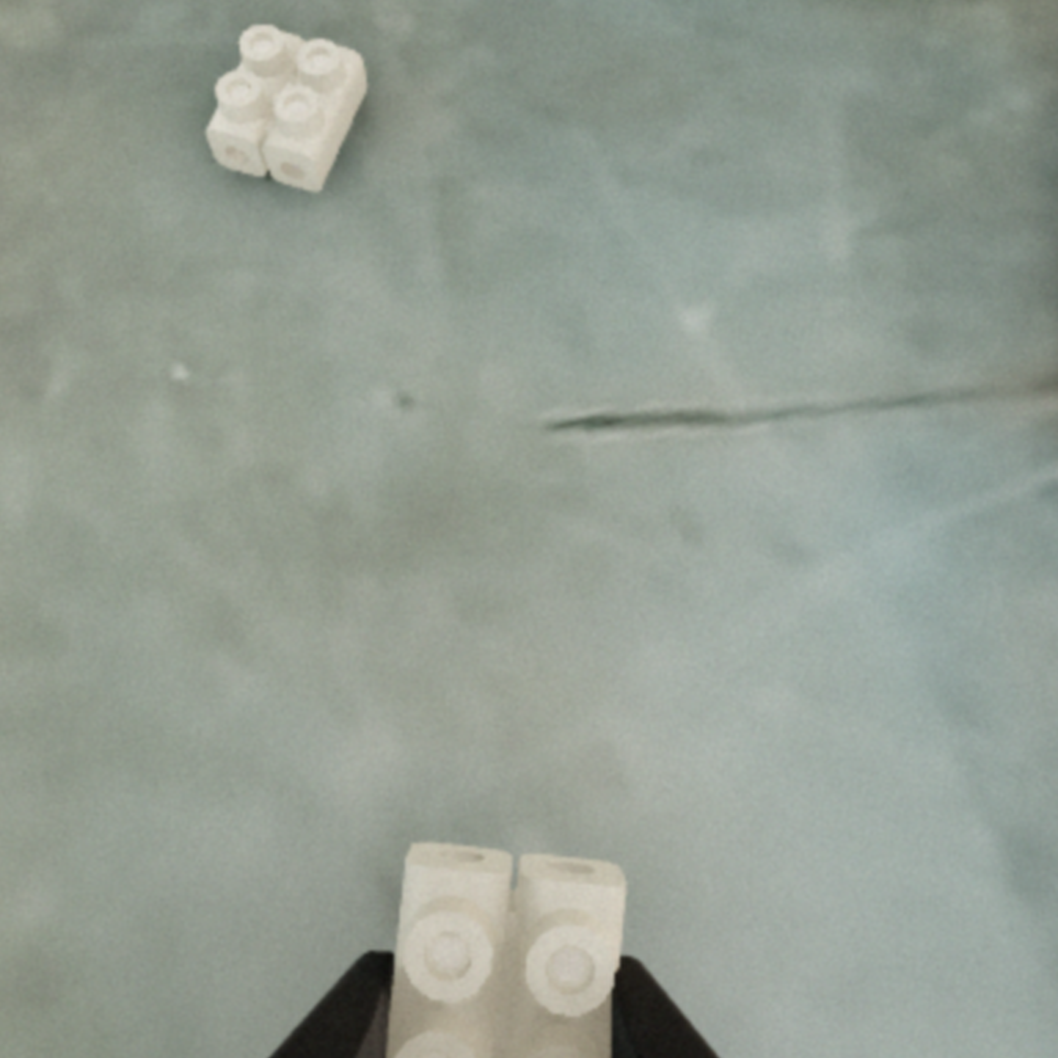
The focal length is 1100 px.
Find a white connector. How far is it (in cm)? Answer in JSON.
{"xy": [285, 106], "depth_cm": 19.0}
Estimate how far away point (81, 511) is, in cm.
18.2
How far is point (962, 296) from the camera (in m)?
0.191
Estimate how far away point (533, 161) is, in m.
0.202
